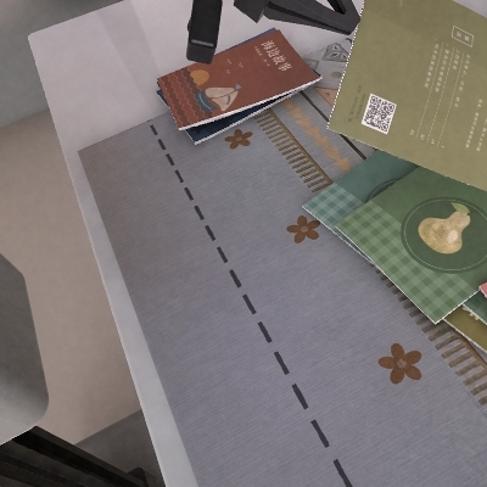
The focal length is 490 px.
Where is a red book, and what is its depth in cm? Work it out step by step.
Pixel: (272, 78)
Endpoints: (169, 107), (299, 55)
Size in the image = sqrt((299 - 169)**2 + (107 - 55)**2) = 140 px
True size ~ 22.5 cm
Distance from the camera = focal length * true size / size in the image = 490 * 22.5 / 140 = 78.8 cm
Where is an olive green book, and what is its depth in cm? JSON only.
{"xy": [413, 73], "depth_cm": 44.8}
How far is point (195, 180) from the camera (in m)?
0.678
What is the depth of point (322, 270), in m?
0.559
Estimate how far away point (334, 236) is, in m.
0.585
